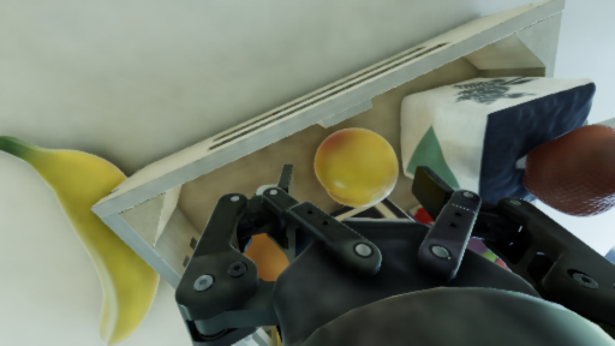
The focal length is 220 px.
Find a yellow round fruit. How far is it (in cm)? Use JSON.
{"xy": [366, 177], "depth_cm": 14.1}
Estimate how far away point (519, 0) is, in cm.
18.6
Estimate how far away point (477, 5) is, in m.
0.179
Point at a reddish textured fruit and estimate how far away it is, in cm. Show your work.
Position in the image: (550, 169)
Edge pixels: (568, 132), (568, 215)
Size in the image = 215 - 132 = 83 px
True size: about 4.5 cm
Depth = focal length * true size / size in the image = 220 * 4.5 / 83 = 11.9 cm
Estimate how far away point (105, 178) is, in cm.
13.9
